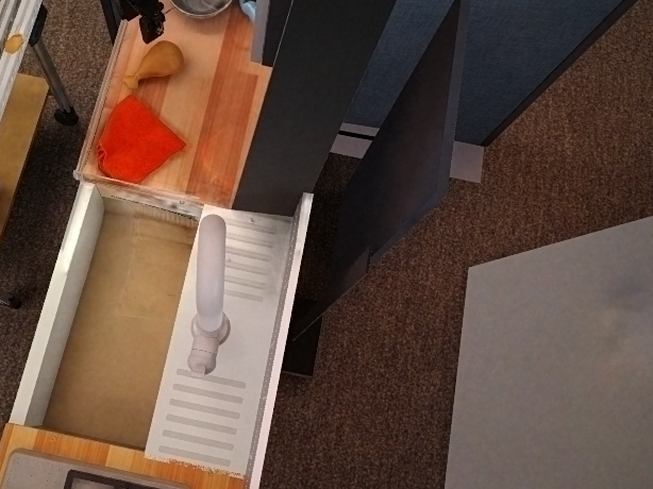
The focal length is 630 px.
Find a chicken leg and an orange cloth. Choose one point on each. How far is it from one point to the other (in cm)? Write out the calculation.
Chicken leg: at (156, 62), depth ≈ 85.4 cm
Orange cloth: at (141, 141), depth ≈ 84.2 cm
Offset in the image plane ≈ 11.1 cm
Depth offset = 85.4 - 84.2 = 1.2 cm
Distance = √(offset in the image plane² + depth offset²) = √(11.1² + 1.2²) = 11.2 cm
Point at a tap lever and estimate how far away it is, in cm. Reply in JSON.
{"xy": [201, 364], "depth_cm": 71.8}
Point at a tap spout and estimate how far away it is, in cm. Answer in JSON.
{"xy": [214, 294], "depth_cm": 58.8}
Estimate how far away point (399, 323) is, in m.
1.338
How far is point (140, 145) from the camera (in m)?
0.840
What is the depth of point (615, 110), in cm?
150.1
